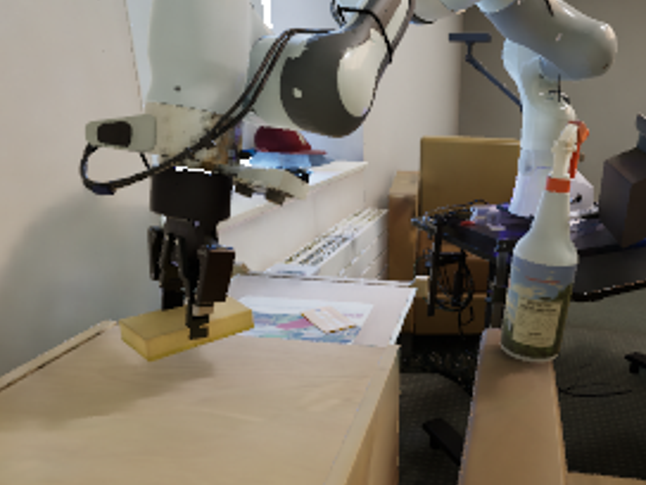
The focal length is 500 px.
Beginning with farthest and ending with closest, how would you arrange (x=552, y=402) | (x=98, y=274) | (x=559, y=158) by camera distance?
1. (x=98, y=274)
2. (x=559, y=158)
3. (x=552, y=402)

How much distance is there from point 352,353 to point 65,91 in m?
0.528

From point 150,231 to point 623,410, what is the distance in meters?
1.689

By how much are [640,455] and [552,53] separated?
49.30 inches

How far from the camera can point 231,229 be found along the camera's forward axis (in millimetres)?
1193

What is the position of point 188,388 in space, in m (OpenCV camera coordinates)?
(-0.126, 0.157, 0.565)

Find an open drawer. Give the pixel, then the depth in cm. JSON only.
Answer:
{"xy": [290, 286], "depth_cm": 95.5}

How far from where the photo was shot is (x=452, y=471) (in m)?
1.369

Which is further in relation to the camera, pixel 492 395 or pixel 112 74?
pixel 112 74

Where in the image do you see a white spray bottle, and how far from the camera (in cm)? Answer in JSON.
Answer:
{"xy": [547, 312], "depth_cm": 58.5}

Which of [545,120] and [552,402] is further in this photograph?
[545,120]

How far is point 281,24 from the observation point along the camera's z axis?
2064 mm

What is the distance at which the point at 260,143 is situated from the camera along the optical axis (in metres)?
1.948

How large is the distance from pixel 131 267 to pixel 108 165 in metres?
0.165

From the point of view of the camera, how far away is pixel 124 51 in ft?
2.935

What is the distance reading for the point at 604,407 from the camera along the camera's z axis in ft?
5.145

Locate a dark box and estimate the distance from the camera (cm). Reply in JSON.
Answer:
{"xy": [623, 203], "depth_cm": 91.1}

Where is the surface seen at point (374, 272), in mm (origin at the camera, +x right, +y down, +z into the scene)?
(223, 116, 1845)

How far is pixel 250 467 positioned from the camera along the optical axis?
43.2 cm

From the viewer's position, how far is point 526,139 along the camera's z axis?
996mm
